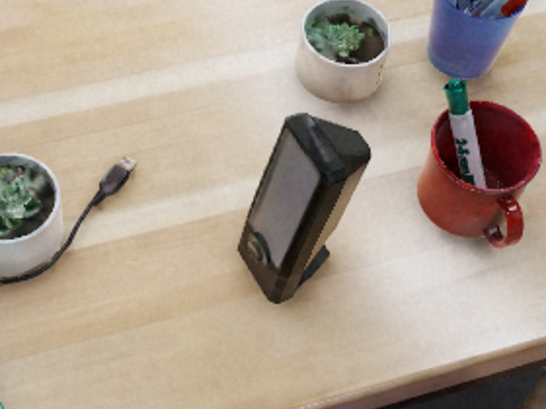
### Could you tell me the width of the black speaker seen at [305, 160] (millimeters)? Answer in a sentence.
A grasp on the black speaker seen at [305, 160] requires a jaw opening of about 67mm.

